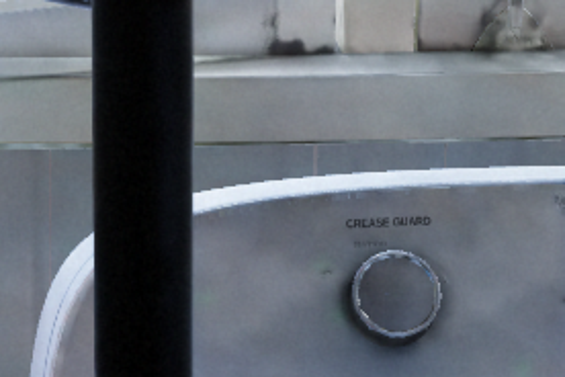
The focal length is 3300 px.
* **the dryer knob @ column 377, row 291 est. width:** 0.05 metres
